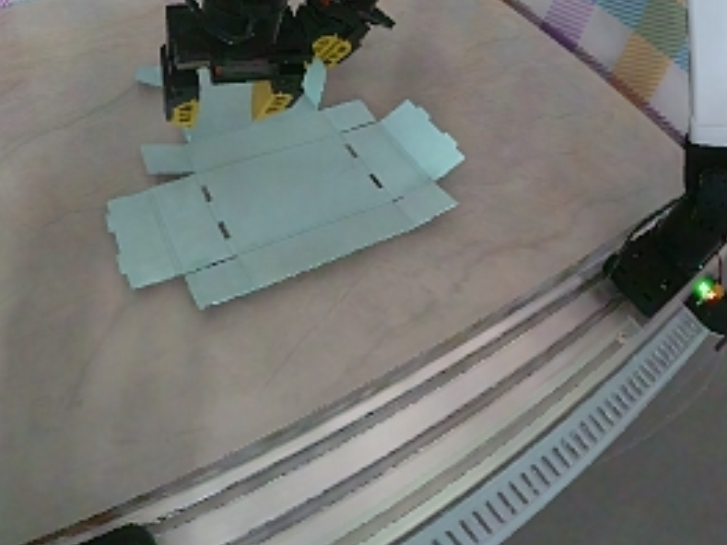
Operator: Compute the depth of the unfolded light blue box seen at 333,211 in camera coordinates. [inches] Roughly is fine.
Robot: 16 in, roughly.
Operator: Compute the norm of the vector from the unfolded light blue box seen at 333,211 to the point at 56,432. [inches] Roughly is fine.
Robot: The distance is about 11 in.
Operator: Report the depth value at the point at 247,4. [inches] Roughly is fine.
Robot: I'd say 10 in.
